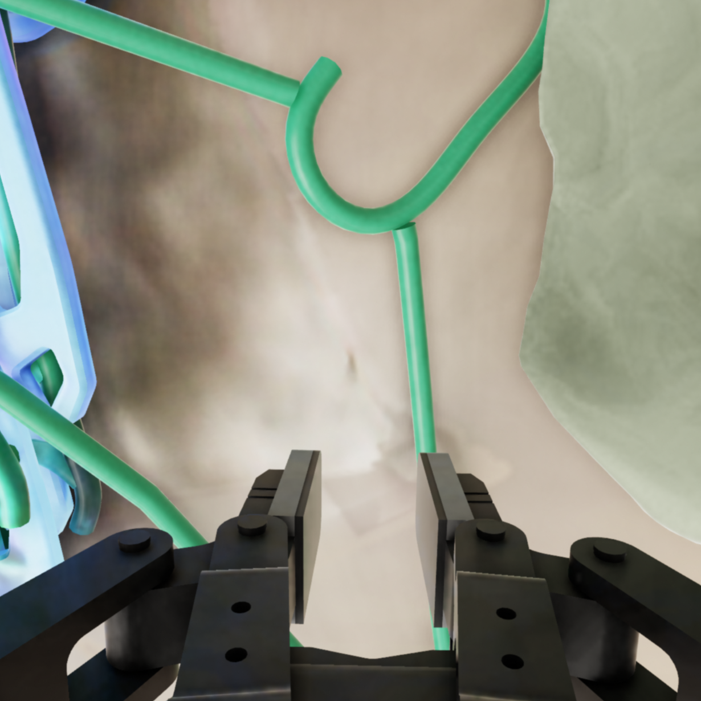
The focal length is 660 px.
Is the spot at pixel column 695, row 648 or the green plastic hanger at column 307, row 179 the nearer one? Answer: the spot at pixel column 695, row 648
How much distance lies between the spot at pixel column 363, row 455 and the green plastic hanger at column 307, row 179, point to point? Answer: approx. 10.2 centimetres
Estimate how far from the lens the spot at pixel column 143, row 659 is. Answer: approx. 10.6 centimetres
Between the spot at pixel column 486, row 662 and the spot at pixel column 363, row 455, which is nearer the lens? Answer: the spot at pixel column 486, row 662
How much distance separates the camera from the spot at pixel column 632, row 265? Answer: approx. 18.0 centimetres
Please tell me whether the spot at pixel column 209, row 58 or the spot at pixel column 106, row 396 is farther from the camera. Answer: the spot at pixel column 106, row 396
